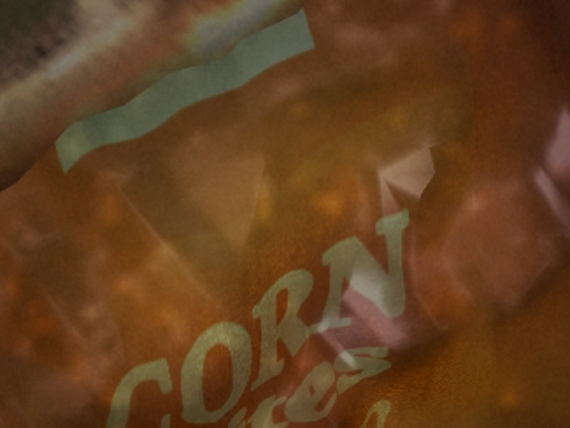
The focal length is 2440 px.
(1) What's the camera's distance to point <269, 135> in millimeters?
Solution: 383 mm
(2) Point <502, 321>: more than 150 mm from the lens or not? Answer yes or no.
Solution: yes
(3) Can you tell how far point <214, 353> is from the camera in millimeters?
Solution: 384 mm
(4) Could you estimate how far point <242, 360> is from the camera in millimeters?
Solution: 381 mm
(5) Give me the direct distance from point <160, 158> to point <242, 360>. Report lengths in millimeters.
Solution: 35 mm
(6) Find the distance between point <160, 158> and the camera. Report lengths in millimeters.
Solution: 387 mm
(7) Please compute the straight-line distance between point <220, 37> and point <502, 321>. Report lengths in millimeters.
Solution: 66 mm
(8) Is point <416, 390> out past 800 mm from the camera? Answer yes or no.
Solution: no
